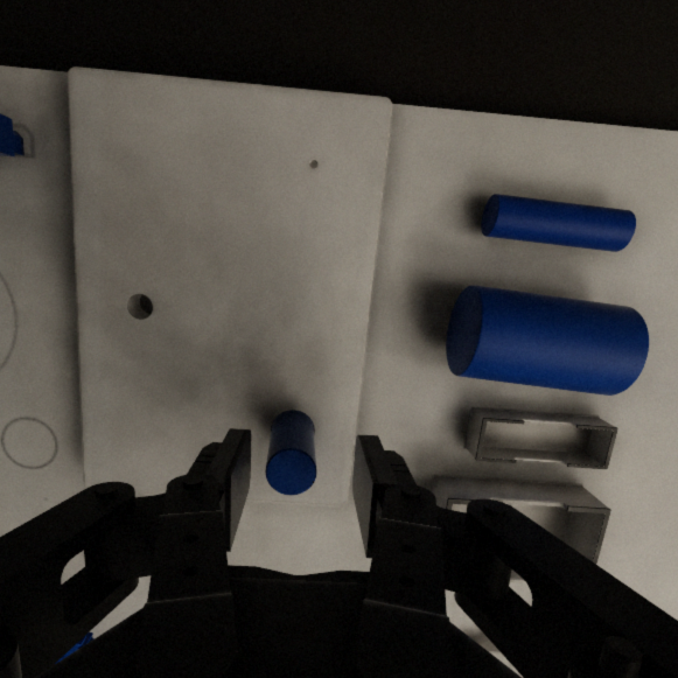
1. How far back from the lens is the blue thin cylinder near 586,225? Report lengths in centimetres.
17.5 centimeters
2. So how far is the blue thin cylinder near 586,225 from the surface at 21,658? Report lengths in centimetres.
19.8 centimeters
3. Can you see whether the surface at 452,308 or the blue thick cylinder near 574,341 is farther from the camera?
the surface at 452,308
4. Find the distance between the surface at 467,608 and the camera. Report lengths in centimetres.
10.7 centimeters
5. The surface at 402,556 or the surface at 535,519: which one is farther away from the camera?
the surface at 535,519
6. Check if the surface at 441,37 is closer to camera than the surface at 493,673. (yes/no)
no
